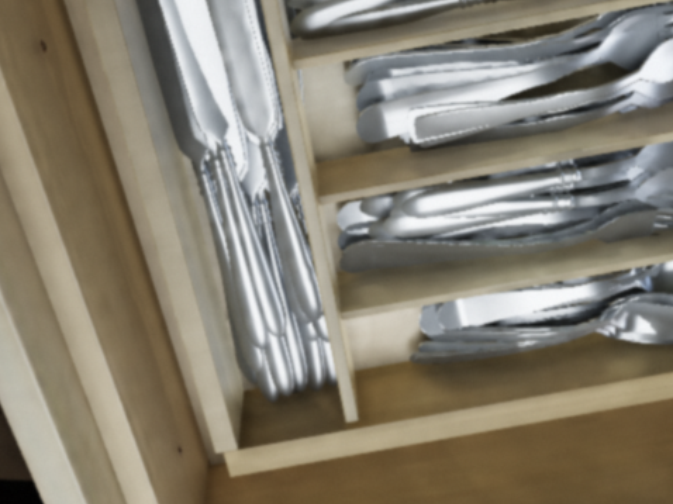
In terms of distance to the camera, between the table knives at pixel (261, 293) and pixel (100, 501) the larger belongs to the table knives at pixel (261, 293).
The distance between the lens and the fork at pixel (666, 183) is 46 centimeters.
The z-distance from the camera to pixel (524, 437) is 54 centimeters.
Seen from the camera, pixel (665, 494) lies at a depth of 48 centimeters.
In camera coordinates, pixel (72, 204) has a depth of 40 centimeters.
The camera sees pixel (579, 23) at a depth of 45 centimeters.
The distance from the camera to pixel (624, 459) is 51 centimeters.
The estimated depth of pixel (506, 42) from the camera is 44 centimeters.
